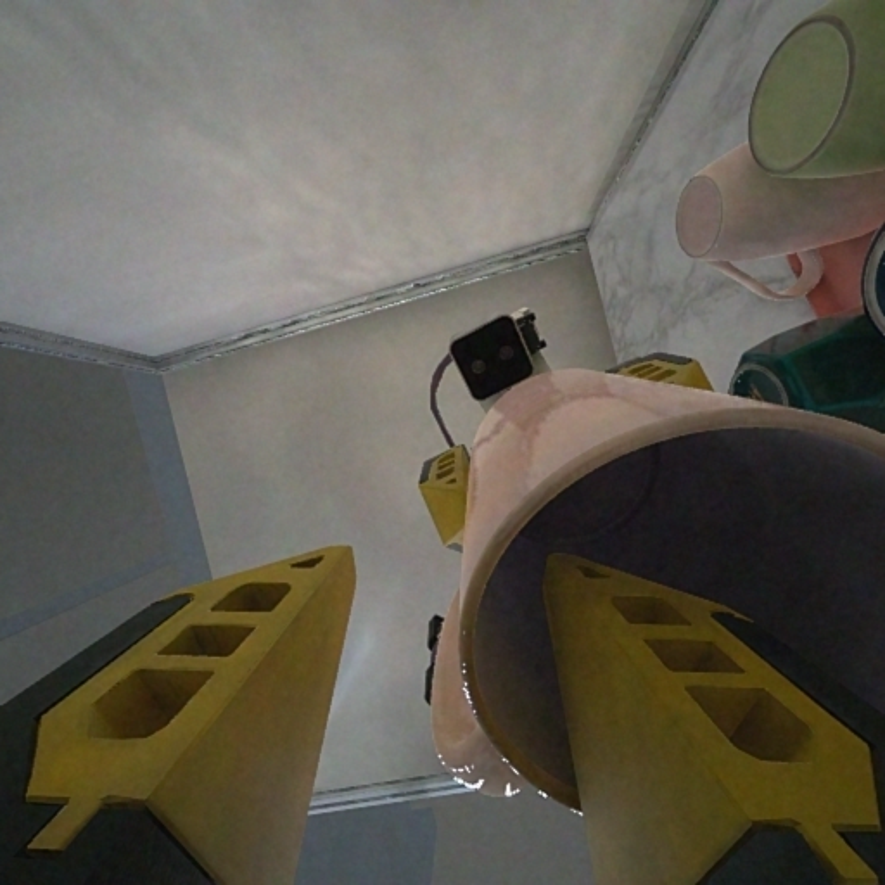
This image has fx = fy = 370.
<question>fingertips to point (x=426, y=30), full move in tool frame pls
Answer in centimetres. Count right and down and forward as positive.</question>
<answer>[-2.7, -23.0, +37.2]</answer>
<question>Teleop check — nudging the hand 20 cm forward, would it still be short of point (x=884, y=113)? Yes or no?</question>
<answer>no</answer>
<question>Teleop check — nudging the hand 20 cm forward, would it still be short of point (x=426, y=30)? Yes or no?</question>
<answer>yes</answer>
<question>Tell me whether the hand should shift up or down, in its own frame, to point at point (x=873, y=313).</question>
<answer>up</answer>
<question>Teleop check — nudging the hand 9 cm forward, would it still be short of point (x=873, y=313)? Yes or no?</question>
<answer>yes</answer>
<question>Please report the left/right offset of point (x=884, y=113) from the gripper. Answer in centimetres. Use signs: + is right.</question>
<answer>+17.5</answer>
